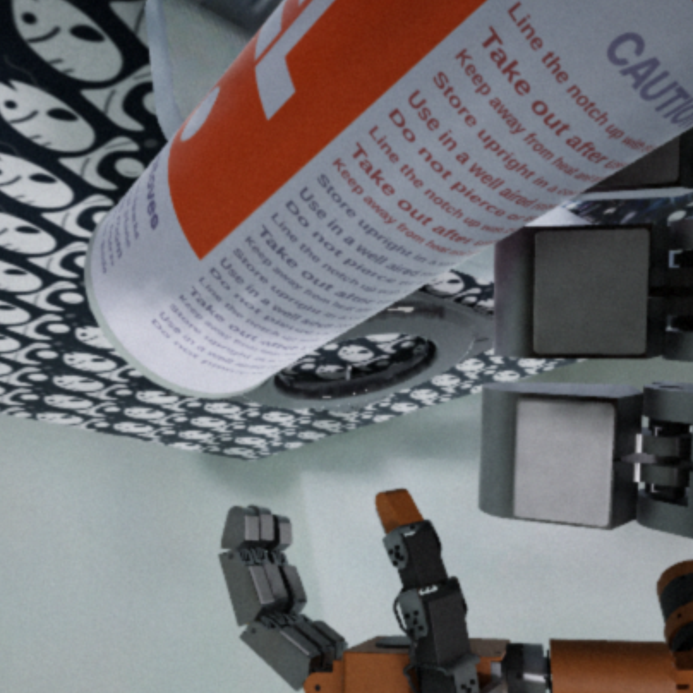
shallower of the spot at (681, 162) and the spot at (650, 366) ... the spot at (681, 162)
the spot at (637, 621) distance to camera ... 75.9 centimeters
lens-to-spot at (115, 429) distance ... 64.0 centimeters
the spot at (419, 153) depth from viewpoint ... 10.6 centimeters
